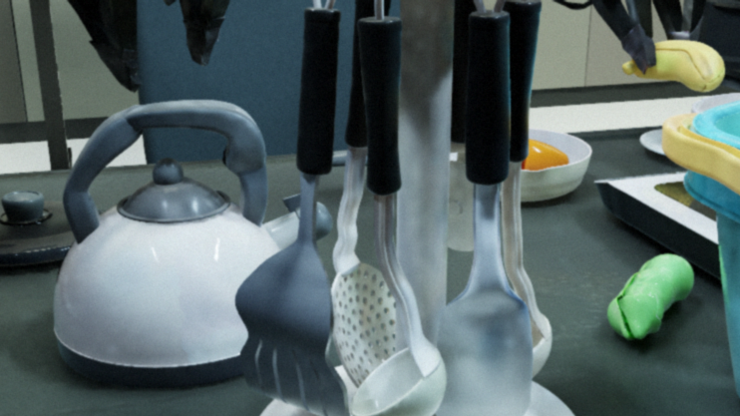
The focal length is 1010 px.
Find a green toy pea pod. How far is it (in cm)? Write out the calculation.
Position in the image: (677, 273)
Edges: (635, 276), (670, 306)
Span in pixels = √((670 − 635)² + (306 − 276)²) = 46 px
Actual span ≈ 2.4 cm
Distance = focal length × actual span ÷ span in pixels = 1010 × 2.4 ÷ 46 = 52.7 cm
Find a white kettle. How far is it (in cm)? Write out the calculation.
Position in the image: (165, 291)
Edges: (164, 388), (191, 99)
Span in pixels = √((191 − 164)² + (388 − 99)²) = 290 px
Actual span ≈ 13.8 cm
Distance = focal length × actual span ÷ span in pixels = 1010 × 13.8 ÷ 290 = 48.1 cm
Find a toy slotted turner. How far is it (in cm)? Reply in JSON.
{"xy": [271, 294], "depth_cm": 37.6}
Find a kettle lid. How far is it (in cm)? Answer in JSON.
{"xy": [201, 204], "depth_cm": 49.4}
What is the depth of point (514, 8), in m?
0.35
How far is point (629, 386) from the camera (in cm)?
48.2
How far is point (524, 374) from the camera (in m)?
0.39
